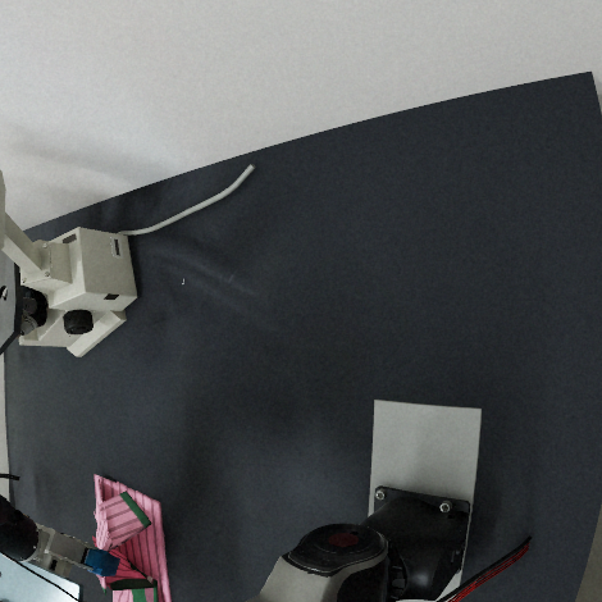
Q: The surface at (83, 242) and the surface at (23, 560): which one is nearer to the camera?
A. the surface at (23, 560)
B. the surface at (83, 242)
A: A. the surface at (23, 560)
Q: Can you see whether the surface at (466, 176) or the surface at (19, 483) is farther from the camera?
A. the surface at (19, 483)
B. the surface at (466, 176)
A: A. the surface at (19, 483)
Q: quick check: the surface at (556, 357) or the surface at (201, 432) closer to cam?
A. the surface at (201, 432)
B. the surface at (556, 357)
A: B. the surface at (556, 357)
